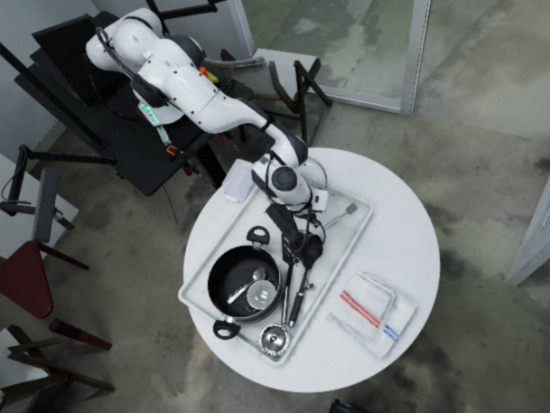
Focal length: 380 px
> How much further from the lens than the spot at (x=304, y=259) is the red stool at (x=16, y=276)? Round it. Use a full sentence.
The range offset of the red stool at (x=16, y=276) beyond the spot at (x=304, y=259) is 2 feet.
> How far away from the viewer does the white striped towel at (x=405, y=312) sit? Round it. Use a full sentence.
In camera coordinates, the white striped towel at (x=405, y=312) has a depth of 4 feet.
> I want to know how far the white striped towel at (x=405, y=312) is from the black pot at (x=225, y=277). Round it. Use a full sentence.
From the white striped towel at (x=405, y=312) to the black pot at (x=225, y=277) it is 2 feet.
> what is distance of the chair at (x=23, y=370) to the camera
Round it. Use a full sentence.
The distance between the camera and the chair at (x=23, y=370) comes out to 5 feet.
> Identify whichever of the spot at (x=182, y=240) and the black pot at (x=225, y=277) lies farther from the camera. Use a full sentence.
In terms of distance to the camera, between the spot at (x=182, y=240) and the black pot at (x=225, y=277) the larger belongs to the spot at (x=182, y=240).
